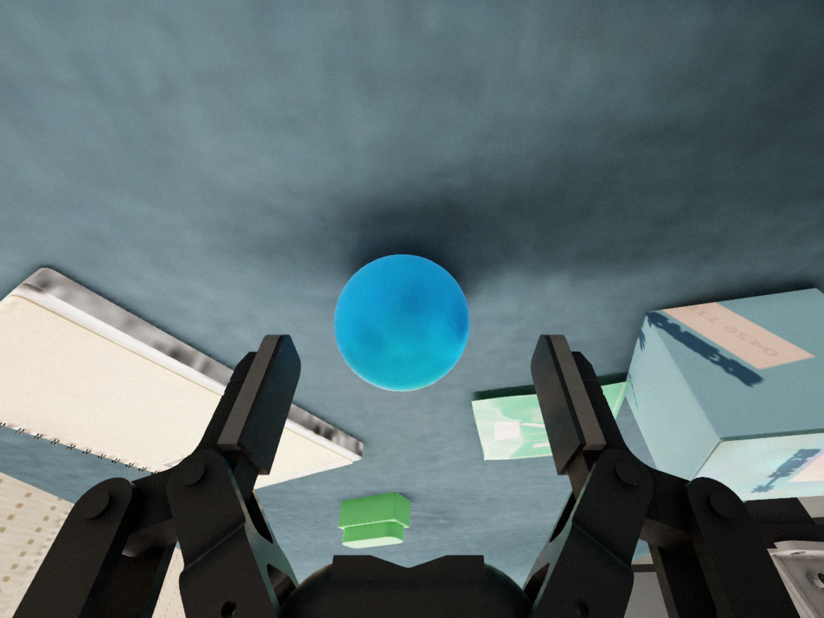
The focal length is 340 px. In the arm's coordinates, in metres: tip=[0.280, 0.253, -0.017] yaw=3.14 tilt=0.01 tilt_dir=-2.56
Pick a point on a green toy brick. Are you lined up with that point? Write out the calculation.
Green toy brick: pixel (371, 512)
Where the gripper would land: (416, 278)
Error right in the image ≈ -0.049 m
Error up in the image ≈ -0.290 m
Image right, in the arm's axes = (cos(yaw), sin(yaw)) = (cos(3.14), sin(3.14)) = (-1.000, 0.002)
Image up, in the arm's axes = (-sin(yaw), cos(yaw)) = (-0.002, -1.000)
Move = error right * image right + error up * image up = -0.049 * (-1.000, 0.002) + (-0.290) * (-0.002, -1.000) = (0.050, 0.290) m
New position = tip + move = (0.280, 0.253) + (0.050, 0.290) = (0.330, 0.543) m
Length of the move = sqrt(0.050^2 + 0.290^2) = 0.294 m
Lined up (within 0.02 m)? 0.294 >= 0.02, so no
